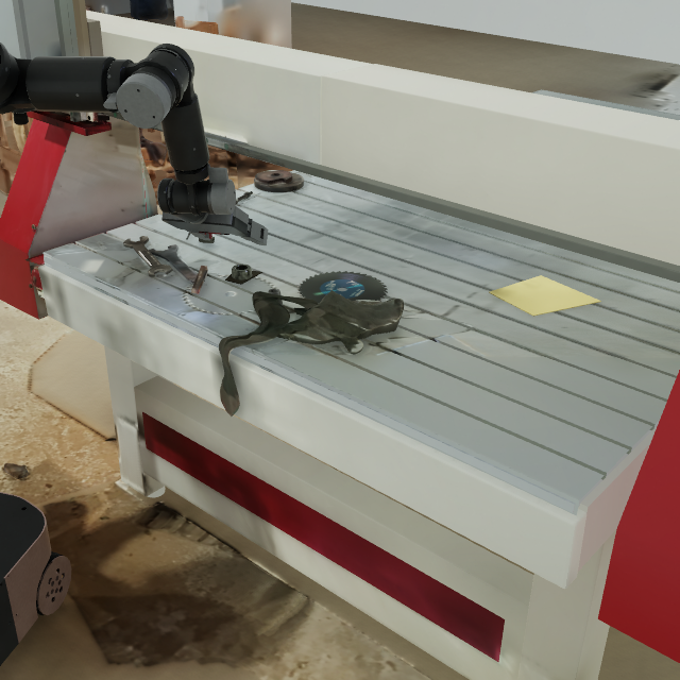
Query: Depth reading at the brown cam disc near (274,176)?
Result: 8.2ft
Query: Using depth, how far is the brown cam disc near (274,176) from the open-end wrench near (139,248)?
Result: 1.8ft
Query: For my depth test, please say which of point (45,69) and the dark flat wrench near (186,271) is the farther object.
Result: the dark flat wrench near (186,271)
